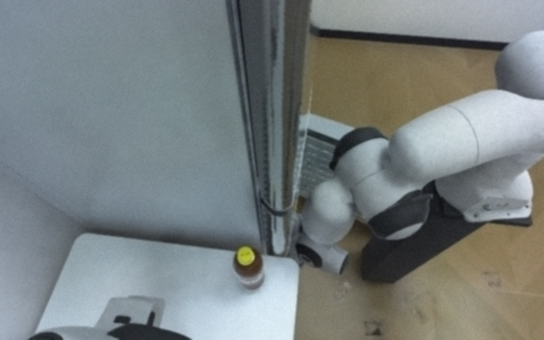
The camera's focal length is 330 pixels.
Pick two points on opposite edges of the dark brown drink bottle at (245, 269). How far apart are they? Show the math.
Real span ≈ 5.8 cm
Edges: (235, 272), (263, 266)
Span in the image = sqrt((263 - 235)^2 + (272 - 266)^2) = 29 px
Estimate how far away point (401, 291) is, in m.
1.507
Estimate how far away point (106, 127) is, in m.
0.463
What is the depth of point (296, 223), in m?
1.054
